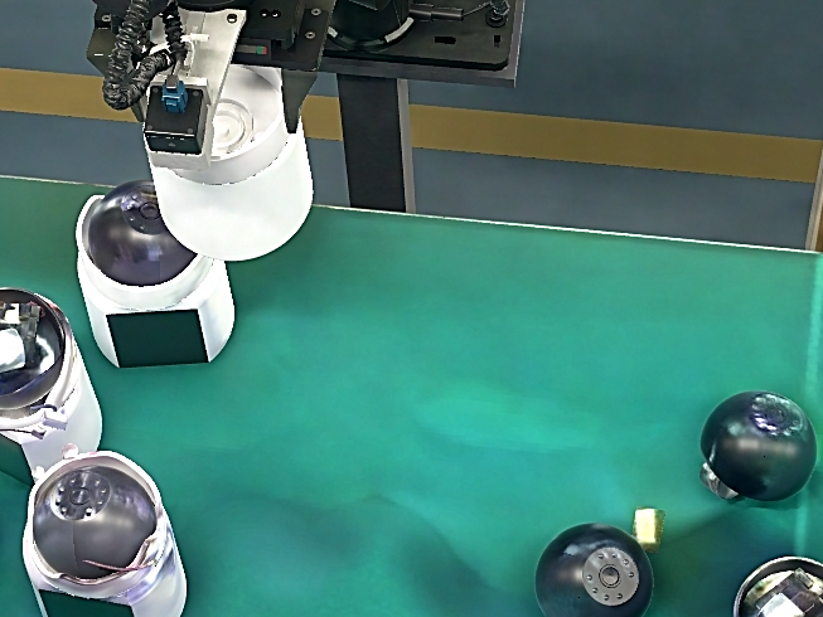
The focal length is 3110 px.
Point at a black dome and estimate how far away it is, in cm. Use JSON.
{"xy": [596, 564], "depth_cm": 190.2}
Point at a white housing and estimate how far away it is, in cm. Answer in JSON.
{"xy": [189, 329], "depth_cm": 197.7}
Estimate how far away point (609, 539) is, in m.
1.910
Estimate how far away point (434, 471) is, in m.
1.989
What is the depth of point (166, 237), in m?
1.912
